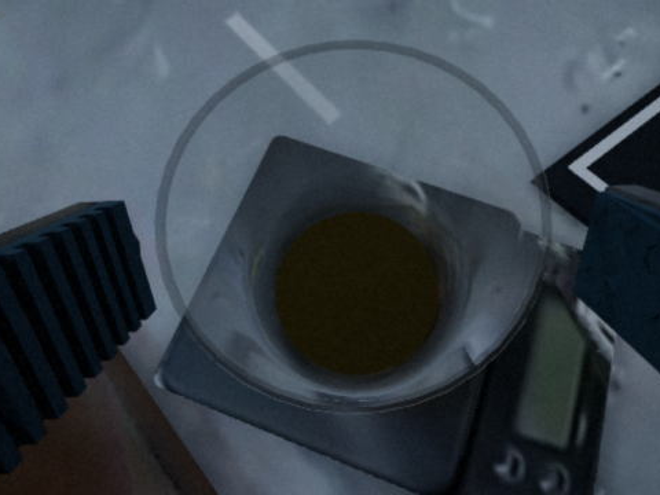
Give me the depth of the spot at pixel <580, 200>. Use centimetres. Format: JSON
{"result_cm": 18.0}
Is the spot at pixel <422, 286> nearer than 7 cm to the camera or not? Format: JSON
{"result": false}
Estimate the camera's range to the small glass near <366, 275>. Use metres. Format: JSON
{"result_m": 0.145}
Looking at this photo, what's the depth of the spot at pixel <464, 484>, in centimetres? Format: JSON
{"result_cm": 14.6}
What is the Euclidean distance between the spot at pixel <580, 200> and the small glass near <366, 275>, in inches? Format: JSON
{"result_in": 5.1}
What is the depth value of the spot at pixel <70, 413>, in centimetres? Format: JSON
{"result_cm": 16.0}
